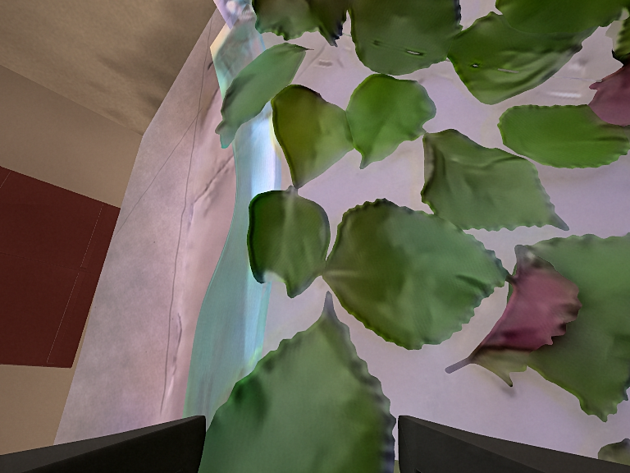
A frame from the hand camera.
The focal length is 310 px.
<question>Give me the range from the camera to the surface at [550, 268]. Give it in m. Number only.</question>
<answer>0.141</answer>
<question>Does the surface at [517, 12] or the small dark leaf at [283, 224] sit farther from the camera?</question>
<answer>surface at [517, 12]</answer>
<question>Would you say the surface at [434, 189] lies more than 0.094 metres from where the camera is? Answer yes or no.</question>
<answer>Yes.</answer>
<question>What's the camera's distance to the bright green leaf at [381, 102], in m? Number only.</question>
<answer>0.218</answer>
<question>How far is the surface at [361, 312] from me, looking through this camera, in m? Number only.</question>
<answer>0.140</answer>
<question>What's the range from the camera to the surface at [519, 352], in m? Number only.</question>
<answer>0.131</answer>
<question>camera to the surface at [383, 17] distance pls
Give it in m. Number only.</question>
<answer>0.219</answer>
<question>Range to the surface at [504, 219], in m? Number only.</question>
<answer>0.164</answer>
